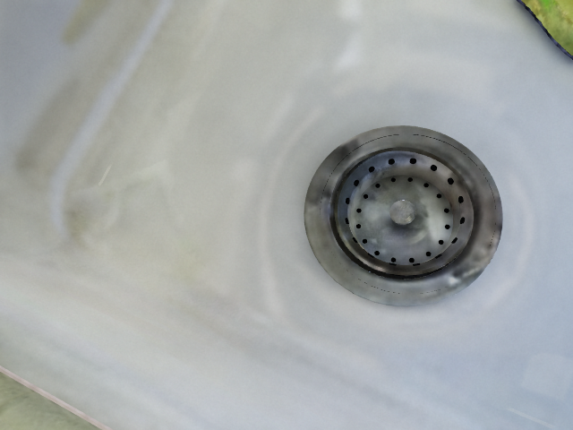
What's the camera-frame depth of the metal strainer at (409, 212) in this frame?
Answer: 29.3 cm
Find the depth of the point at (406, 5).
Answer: 32.9 cm
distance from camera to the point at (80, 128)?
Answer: 30.3 cm
